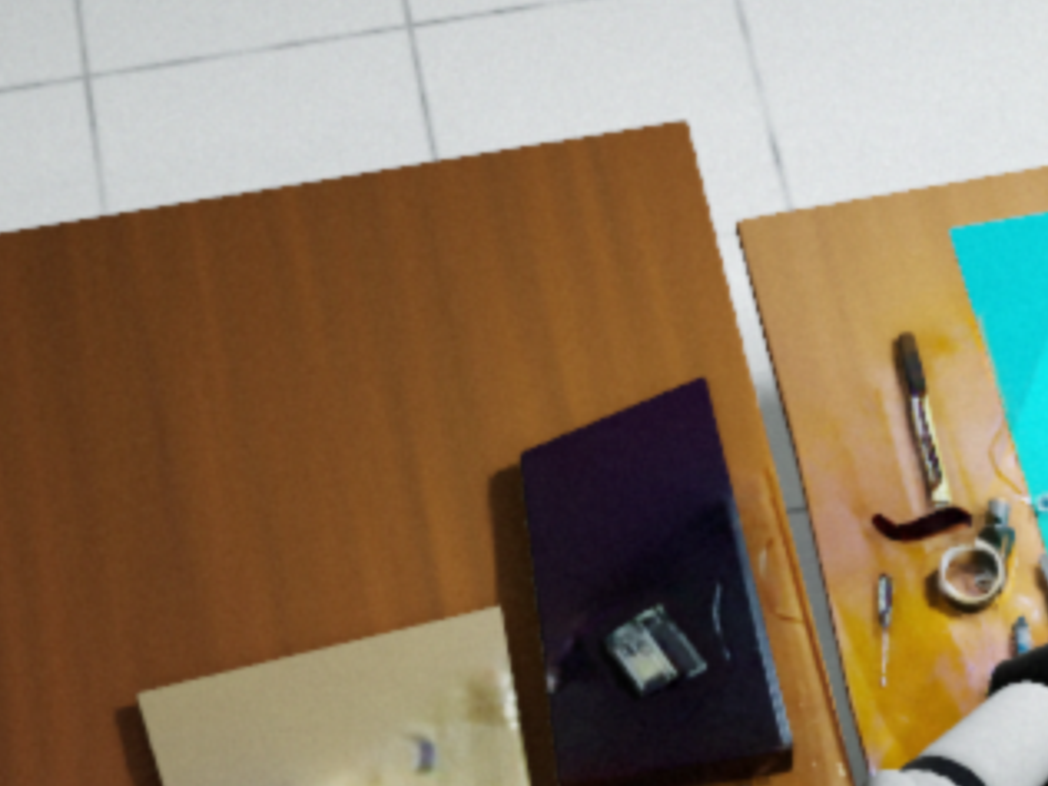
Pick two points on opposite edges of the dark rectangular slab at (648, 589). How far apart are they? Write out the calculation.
True span ≈ 15.1 cm
Opposite edges: (537, 606), (752, 574)
Apparent span = √((752 - 537)² + (606 - 574)²) = 217 px
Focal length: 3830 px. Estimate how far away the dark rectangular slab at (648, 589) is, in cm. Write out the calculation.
Depth = focal length × true span / apparent span = 3830 × 15.1 / 217 = 266.5 cm
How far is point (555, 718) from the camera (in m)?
2.61
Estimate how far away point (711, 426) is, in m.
2.73
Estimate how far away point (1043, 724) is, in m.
2.10
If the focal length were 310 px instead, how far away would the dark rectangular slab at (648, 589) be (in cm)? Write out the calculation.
Depth = focal length × true span / apparent span = 310 × 15.1 / 217 = 21.6 cm
